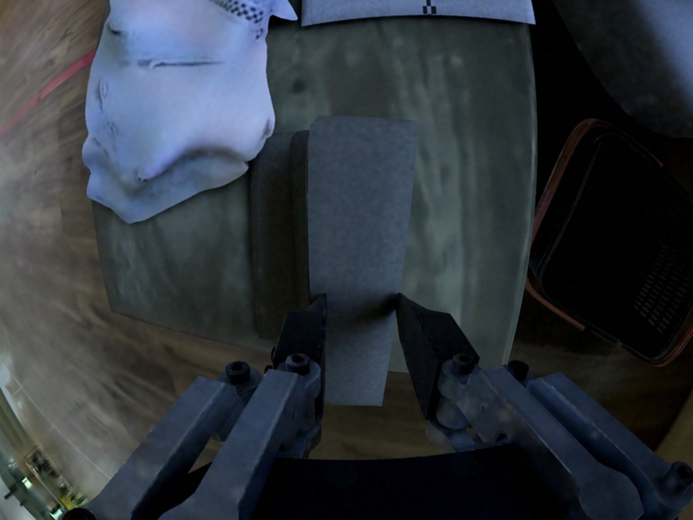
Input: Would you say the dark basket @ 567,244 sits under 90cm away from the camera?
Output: Yes.
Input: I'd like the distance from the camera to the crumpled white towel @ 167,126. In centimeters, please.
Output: 14.5cm.
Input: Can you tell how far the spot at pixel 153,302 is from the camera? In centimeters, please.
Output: 26.0cm.
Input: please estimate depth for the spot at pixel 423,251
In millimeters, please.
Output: 185mm.
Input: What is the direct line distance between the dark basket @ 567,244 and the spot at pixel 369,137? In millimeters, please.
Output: 554mm.
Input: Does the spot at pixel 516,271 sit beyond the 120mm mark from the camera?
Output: Yes.
